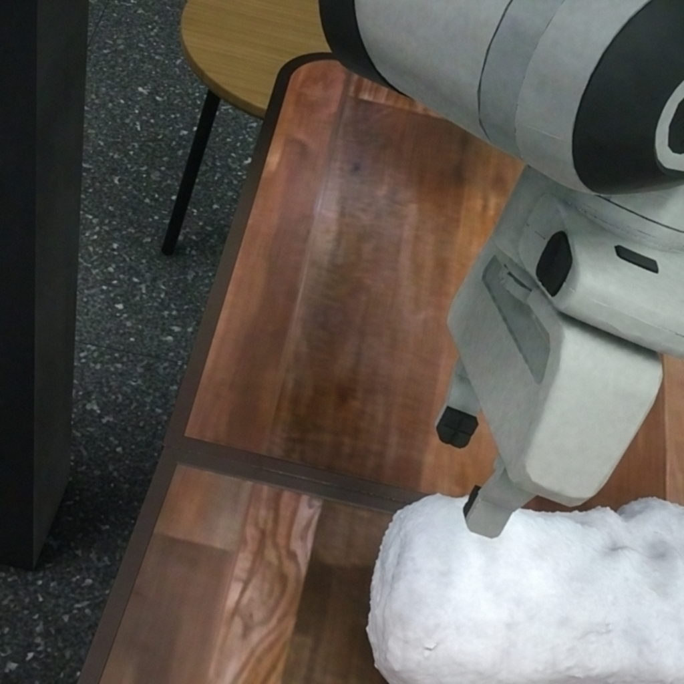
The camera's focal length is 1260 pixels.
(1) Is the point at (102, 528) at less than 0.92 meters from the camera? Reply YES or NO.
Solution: NO
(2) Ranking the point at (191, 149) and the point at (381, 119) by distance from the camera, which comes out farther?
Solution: the point at (191, 149)
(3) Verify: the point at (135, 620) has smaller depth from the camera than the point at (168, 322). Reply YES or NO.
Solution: YES
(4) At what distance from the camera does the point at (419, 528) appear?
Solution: approx. 0.64 meters
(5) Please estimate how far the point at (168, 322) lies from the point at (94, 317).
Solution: approx. 0.10 meters
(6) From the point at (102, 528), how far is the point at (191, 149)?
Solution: approx. 0.54 meters
